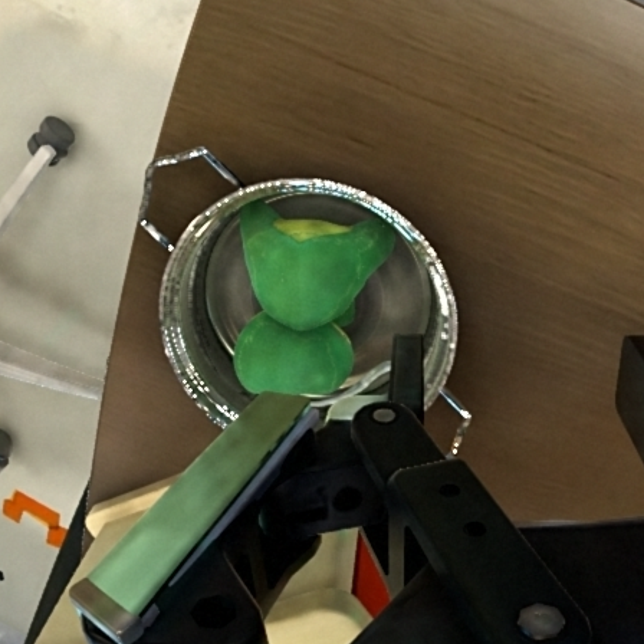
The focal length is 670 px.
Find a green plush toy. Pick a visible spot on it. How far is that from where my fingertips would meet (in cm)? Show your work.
Where the fingertips would meet: pixel (521, 361), depth ≈ 16.9 cm
Green plush toy: pixel (298, 285), depth ≈ 20.5 cm
Ahead = object depth - fingertip depth = 20.5 - 16.9 = 3.6 cm
Right of the fingertips ≈ -6.4 cm
Down from the fingertips ≈ -1.8 cm
Total distance = sqrt(ahead^2 + right^2 + down^2) = sqrt(3.6^2 + (-6.4)^2 + (-1.8)^2) = 7.6 cm
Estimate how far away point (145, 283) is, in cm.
24.2
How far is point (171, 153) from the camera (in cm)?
22.7
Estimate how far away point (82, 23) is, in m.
0.869
